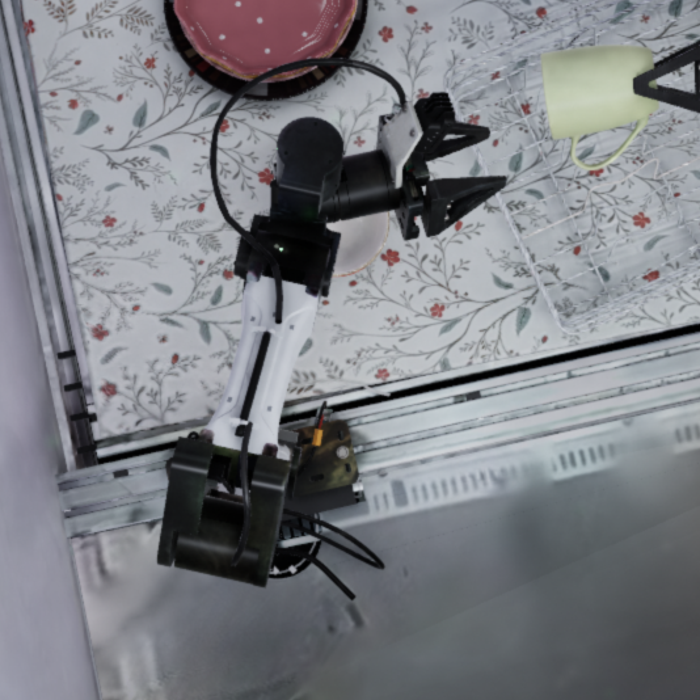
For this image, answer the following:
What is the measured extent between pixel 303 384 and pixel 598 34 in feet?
1.645

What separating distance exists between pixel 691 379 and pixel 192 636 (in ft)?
2.004

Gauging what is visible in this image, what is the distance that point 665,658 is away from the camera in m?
1.535

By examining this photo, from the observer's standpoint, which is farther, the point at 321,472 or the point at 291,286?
the point at 321,472

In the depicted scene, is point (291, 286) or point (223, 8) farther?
point (223, 8)

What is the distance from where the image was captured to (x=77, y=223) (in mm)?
1569

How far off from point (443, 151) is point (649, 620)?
1.875 ft

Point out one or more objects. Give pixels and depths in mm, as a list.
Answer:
- white wire dish rack (515,235): 1444 mm
- light green mug (593,80): 1301 mm

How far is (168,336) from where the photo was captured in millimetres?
1562

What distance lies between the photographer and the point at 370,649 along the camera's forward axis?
154.0cm

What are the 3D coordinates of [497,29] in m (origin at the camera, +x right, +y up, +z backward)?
(0.164, 0.357, -1.576)

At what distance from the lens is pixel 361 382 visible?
5.109 ft

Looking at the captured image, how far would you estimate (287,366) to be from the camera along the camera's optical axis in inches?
46.32

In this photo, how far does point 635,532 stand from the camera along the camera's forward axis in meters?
1.542

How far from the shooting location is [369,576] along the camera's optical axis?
5.058 feet

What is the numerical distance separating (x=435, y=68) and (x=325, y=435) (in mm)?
425

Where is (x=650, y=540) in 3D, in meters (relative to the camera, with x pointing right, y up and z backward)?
(0.326, -0.207, -1.541)
